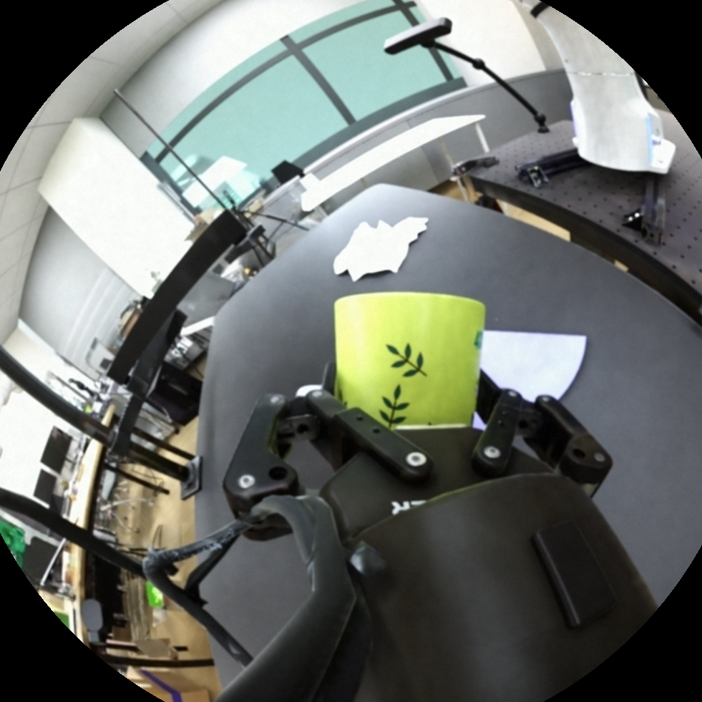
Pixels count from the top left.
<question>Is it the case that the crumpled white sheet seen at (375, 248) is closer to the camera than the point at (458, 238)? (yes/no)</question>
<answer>no</answer>
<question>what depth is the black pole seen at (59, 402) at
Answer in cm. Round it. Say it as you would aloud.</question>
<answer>twenty-three centimetres</answer>
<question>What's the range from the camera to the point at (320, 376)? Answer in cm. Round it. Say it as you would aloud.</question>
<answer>thirty-seven centimetres</answer>
